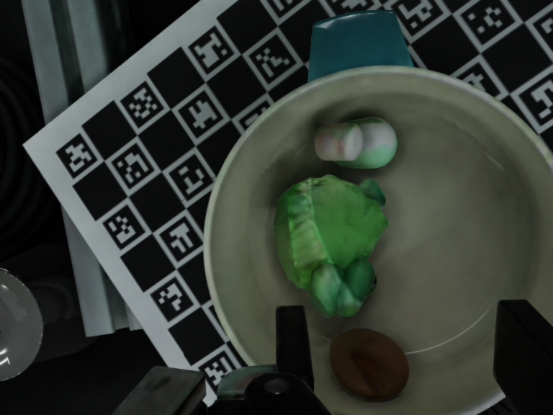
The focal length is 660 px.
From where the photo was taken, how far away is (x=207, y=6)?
0.958 ft

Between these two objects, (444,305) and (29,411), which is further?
(29,411)

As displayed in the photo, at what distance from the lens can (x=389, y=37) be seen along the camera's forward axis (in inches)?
8.62

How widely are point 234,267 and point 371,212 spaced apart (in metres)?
0.06

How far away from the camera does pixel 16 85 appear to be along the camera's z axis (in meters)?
0.36

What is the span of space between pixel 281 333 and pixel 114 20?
9.37 inches

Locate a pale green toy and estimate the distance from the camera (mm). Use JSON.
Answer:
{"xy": [346, 140], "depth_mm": 249}

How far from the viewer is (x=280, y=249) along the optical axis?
0.884ft

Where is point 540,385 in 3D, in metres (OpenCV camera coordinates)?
(0.056, 0.037, 0.140)

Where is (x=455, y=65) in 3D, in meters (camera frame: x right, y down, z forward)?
(0.073, -0.058, 0.272)

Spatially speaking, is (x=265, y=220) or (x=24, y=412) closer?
(x=265, y=220)

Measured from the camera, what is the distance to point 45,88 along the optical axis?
12.53 inches

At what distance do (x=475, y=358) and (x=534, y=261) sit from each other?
4.5 centimetres

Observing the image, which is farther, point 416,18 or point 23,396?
point 23,396

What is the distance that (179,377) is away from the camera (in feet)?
0.39

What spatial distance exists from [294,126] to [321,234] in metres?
0.05

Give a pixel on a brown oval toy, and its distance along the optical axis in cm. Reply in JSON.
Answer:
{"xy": [377, 379], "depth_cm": 24.6}

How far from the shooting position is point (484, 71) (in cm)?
27.0

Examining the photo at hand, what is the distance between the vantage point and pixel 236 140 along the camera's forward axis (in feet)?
0.96
